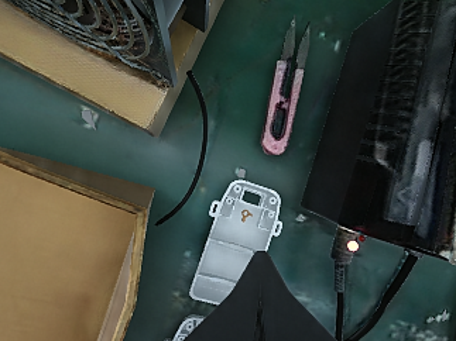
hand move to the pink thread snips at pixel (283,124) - 1.6 cm to the right, 1.4 cm up, 13.4 cm forward
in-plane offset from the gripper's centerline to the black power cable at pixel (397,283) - 10.5 cm to the right, 9.9 cm down
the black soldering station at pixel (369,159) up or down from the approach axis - up
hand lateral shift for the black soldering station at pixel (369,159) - 5.8 cm to the right
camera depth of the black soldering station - 16.7 cm
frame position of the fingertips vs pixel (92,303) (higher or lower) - higher
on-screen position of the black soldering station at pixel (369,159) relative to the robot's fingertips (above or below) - above
